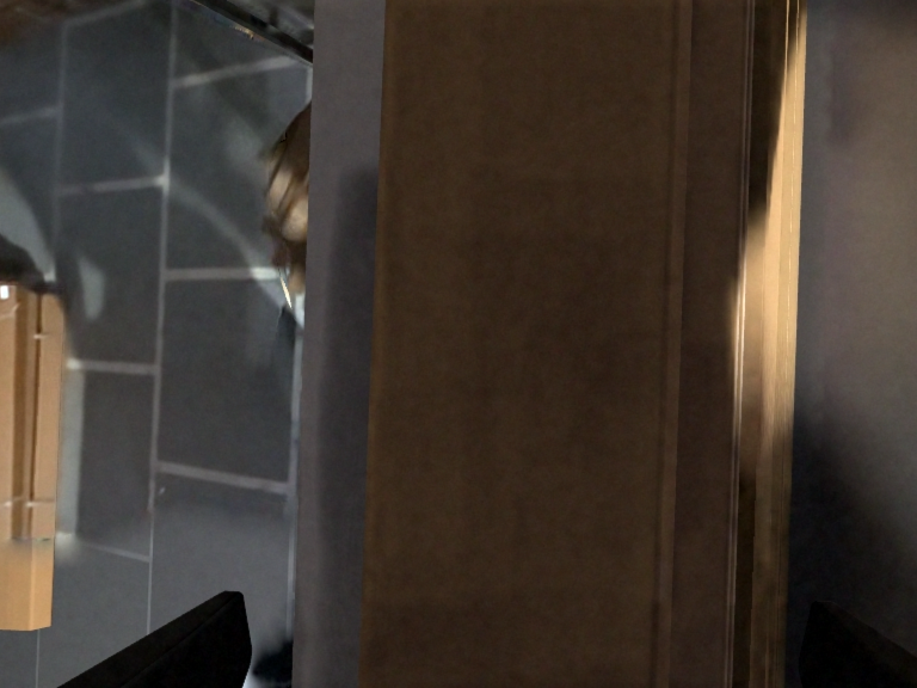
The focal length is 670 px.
The Euclidean distance from the gripper fingertips to the surface at 739,257 is 3 inches.
Measured along the approach axis, the fingertips are short of the surface at 731,355 by 1 inch.
Horizontally, the surface at 762,276 is offset from the gripper to the right.
In the gripper frame, the surface at 762,276's up/down displacement from the approach line is 2 inches up.
In this camera frame, the fingers aim at the surface at 731,355 once they move up.
